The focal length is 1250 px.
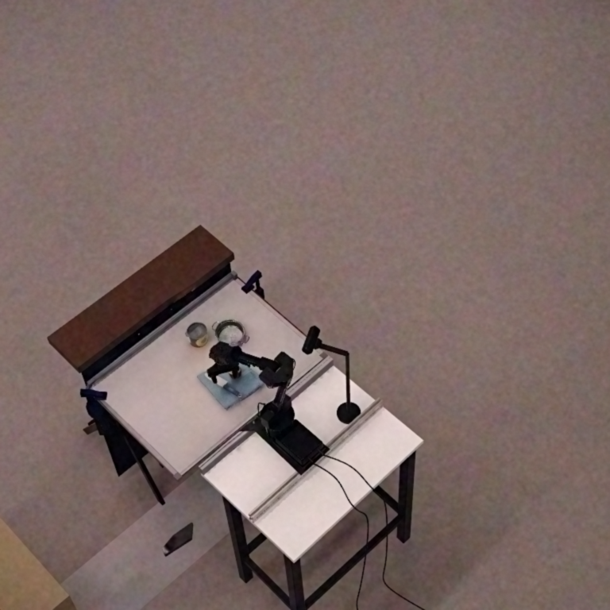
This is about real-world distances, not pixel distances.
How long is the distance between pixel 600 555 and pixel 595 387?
2.261ft

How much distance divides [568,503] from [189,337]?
152.7 centimetres

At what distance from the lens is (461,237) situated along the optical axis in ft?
17.04

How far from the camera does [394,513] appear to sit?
14.727 ft

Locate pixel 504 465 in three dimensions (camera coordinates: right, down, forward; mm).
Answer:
(734, 591, 4580)

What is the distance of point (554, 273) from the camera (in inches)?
199.49

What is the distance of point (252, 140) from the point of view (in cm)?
555.2

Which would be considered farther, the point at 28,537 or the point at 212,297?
the point at 28,537

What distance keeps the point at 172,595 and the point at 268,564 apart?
1.152 feet

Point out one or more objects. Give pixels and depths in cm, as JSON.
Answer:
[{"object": "silver pot", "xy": [225, 328], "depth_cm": 409.0}, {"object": "patterned can", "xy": [197, 332], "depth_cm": 403.1}]

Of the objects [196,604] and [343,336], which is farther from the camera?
[343,336]

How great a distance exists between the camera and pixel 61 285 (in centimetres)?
513.7

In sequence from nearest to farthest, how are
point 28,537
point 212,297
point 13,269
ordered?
point 212,297
point 28,537
point 13,269

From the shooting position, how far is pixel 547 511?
4.47m

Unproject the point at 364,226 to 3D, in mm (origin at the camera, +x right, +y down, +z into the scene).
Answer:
(249, -329, 5247)

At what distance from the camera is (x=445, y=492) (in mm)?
4529

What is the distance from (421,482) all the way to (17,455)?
1.52m

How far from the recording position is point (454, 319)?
4959 millimetres
